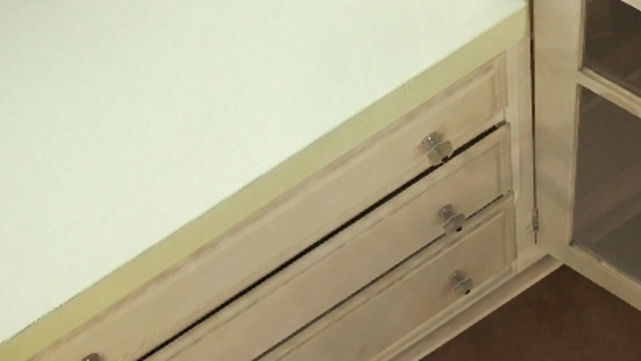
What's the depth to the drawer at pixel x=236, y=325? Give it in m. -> 1.6
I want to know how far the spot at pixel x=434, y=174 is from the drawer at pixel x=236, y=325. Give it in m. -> 0.3
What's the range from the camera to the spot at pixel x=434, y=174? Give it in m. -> 1.6
